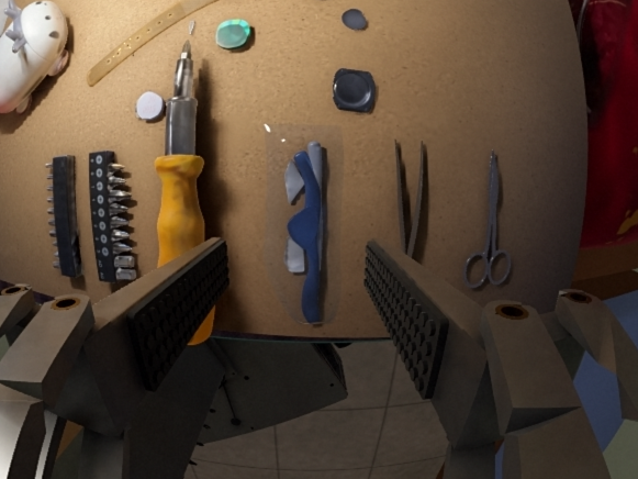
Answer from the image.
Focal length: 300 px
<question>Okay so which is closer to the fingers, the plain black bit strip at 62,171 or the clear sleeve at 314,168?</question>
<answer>the clear sleeve</answer>
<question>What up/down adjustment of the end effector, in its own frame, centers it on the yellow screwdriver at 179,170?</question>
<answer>up: 40 mm</answer>
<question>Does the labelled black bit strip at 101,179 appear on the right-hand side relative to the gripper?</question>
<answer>no</answer>
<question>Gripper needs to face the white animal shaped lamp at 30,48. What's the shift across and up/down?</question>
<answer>left: 187 mm and up: 135 mm</answer>
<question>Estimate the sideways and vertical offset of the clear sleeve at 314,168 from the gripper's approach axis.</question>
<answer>right: 9 mm and up: 40 mm</answer>
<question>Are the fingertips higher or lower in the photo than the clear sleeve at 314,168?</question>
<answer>lower</answer>
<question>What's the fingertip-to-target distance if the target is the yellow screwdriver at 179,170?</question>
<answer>roughly 75 mm</answer>
